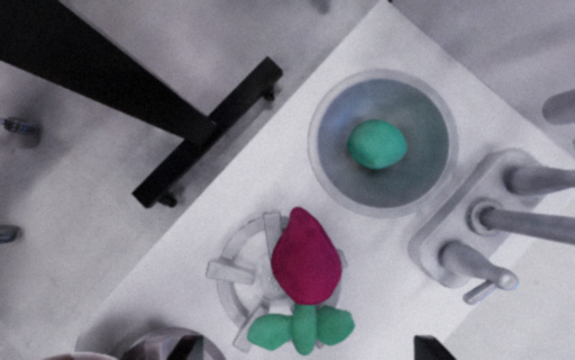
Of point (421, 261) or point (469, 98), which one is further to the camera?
point (469, 98)

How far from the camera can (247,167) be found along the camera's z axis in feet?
0.677

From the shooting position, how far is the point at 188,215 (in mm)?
206

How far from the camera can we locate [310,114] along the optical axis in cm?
20.6

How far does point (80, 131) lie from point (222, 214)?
84.5cm

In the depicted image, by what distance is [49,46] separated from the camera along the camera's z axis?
193mm

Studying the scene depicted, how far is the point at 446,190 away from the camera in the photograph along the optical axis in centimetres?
20.0

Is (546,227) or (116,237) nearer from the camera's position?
(546,227)

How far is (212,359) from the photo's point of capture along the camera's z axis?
0.189 meters

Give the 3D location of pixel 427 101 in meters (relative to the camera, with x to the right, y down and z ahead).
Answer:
(0.158, -0.088, 0.208)

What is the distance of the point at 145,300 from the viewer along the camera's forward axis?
20.5 cm

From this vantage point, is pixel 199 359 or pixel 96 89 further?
pixel 96 89

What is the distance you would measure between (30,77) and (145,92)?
2.718ft

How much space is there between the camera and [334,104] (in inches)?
8.59

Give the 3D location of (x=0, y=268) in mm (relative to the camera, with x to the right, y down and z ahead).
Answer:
(-1031, 317, 661)

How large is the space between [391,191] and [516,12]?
0.595 feet

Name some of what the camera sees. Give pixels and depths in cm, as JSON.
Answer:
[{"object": "plush toy", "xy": [297, 262], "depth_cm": 13.9}, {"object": "green ball", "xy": [377, 153], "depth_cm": 20.7}, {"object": "toy tap spout", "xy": [532, 223], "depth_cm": 13.9}, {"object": "toy tap knob", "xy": [550, 181], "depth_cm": 15.3}]

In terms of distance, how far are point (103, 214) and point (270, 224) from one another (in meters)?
0.798
